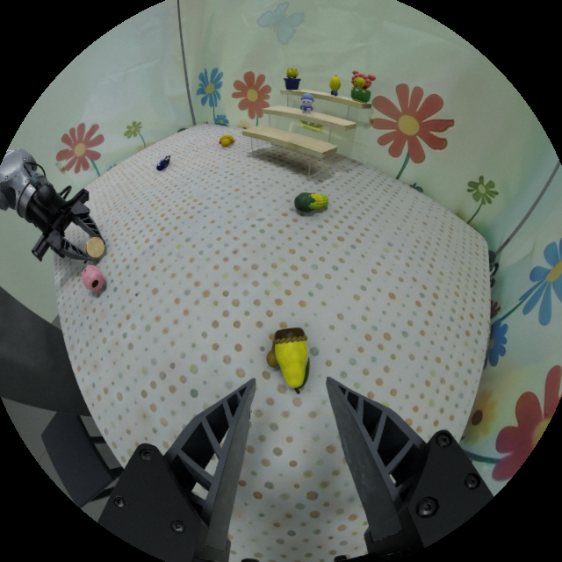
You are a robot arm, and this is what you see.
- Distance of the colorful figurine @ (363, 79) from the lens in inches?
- 8.9 inches from the camera.
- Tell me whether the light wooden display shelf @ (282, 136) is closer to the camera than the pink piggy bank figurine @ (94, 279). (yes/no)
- No
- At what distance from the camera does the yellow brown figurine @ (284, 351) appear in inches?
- The camera is 6.2 inches from the yellow brown figurine @ (284, 351).
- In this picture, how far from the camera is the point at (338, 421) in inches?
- Close to 2.9 inches.
